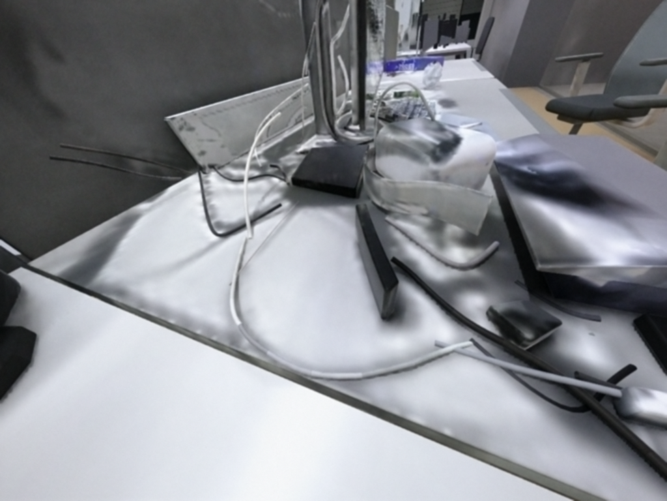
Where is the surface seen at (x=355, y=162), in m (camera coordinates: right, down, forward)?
(0.042, -0.169, 0.417)

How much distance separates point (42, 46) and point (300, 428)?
0.561 m

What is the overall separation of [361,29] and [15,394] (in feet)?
1.631

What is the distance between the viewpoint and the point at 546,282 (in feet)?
0.676

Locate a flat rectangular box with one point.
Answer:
(344, 175)

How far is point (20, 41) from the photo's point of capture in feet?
0.918

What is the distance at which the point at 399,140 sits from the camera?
31.0 cm

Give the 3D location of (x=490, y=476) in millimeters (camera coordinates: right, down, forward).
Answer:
(86, 123, 119)

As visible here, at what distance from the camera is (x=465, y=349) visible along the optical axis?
0.165m

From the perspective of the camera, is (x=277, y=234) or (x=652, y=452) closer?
(x=652, y=452)

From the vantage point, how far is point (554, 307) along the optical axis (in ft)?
0.612

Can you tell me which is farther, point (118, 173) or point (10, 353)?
point (118, 173)

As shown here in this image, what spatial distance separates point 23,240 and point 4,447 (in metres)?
0.303

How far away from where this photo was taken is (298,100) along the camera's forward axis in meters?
0.803

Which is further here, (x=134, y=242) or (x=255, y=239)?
(x=134, y=242)

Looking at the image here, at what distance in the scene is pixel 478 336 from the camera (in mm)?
175

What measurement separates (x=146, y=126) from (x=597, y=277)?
0.661 meters

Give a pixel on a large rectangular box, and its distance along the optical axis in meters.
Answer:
(590,197), 0.206 meters

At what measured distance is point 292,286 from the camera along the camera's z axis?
9.14 inches
